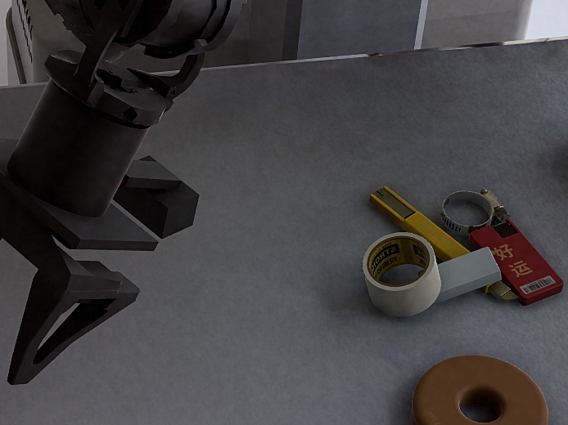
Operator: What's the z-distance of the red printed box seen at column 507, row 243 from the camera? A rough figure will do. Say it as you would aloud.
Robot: one hundred thirty-five centimetres
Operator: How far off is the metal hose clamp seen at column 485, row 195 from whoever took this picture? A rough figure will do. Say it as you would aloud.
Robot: one hundred thirty-eight centimetres
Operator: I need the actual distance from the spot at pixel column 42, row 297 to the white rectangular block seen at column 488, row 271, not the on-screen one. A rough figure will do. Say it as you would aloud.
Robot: forty-one centimetres
